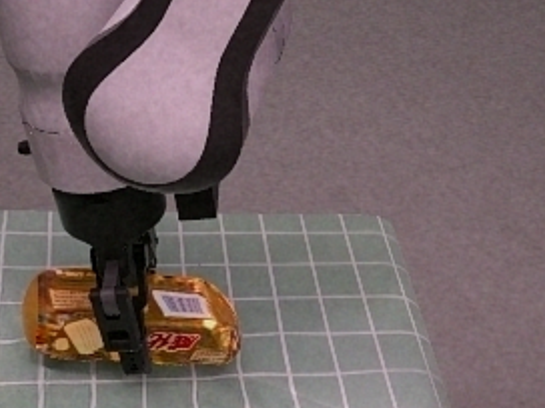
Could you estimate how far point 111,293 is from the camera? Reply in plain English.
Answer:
In camera coordinates, point 111,293 has a depth of 0.710 m.
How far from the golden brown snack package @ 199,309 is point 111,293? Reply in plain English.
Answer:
The direct distance between point 111,293 and the golden brown snack package @ 199,309 works out to 0.098 m.
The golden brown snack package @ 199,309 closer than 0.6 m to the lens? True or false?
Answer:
false
